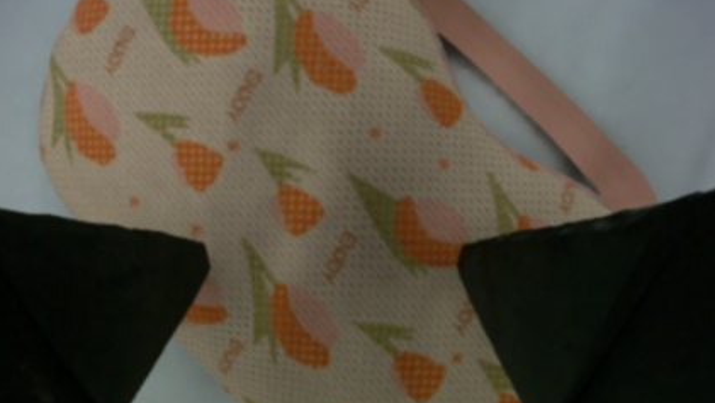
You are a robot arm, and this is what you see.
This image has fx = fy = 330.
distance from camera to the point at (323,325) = 12.5 centimeters
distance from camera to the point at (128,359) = 7.1 centimeters
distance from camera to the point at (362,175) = 12.5 centimeters
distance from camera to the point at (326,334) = 12.5 centimeters
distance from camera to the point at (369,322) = 12.4 centimeters
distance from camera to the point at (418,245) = 12.5 centimeters
